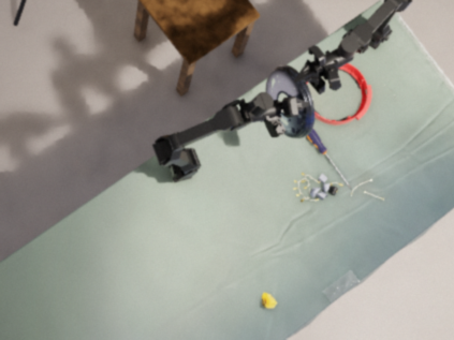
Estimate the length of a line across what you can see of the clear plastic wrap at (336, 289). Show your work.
Actual span ≈ 12.4 cm
Edges: (326, 297), (355, 275)
Span in pixels = √((355 − 326)² + (297 − 275)²) = 36 px
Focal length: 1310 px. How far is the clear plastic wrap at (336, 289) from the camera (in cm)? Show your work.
Depth = focal length × actual span / span in pixels = 1310 × 12.4 / 36 = 451.2 cm
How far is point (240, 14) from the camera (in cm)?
496.4
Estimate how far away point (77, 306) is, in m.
4.263
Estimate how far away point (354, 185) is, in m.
4.508
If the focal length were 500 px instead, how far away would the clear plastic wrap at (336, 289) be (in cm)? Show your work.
Depth = focal length × actual span / span in pixels = 500 × 12.4 / 36 = 172.2 cm
